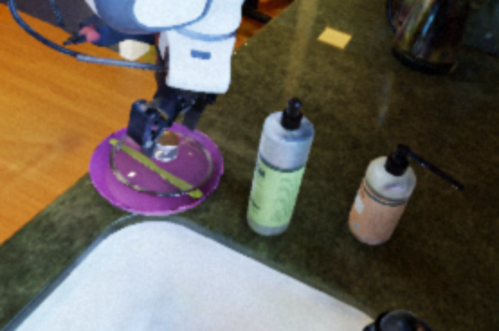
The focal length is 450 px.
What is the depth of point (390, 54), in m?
1.111
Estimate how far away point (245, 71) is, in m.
0.928
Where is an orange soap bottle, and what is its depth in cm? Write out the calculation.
Location: (382, 193)
Edges: (358, 192), (402, 212)
Size in pixels = √((402 - 358)² + (212 - 192)²) = 48 px
Physical size ≈ 6.3 cm
Distance = focal length × physical size / size in pixels = 450 × 6.3 / 48 = 59.1 cm
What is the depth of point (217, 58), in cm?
47.9
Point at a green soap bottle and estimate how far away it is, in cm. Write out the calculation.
Location: (271, 220)
Edges: (256, 170), (300, 179)
Size in pixels = √((300 - 256)² + (179 - 170)²) = 45 px
Physical size ≈ 5.7 cm
Distance = focal length × physical size / size in pixels = 450 × 5.7 / 45 = 57.0 cm
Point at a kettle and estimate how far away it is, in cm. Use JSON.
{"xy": [427, 47], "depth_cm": 103.2}
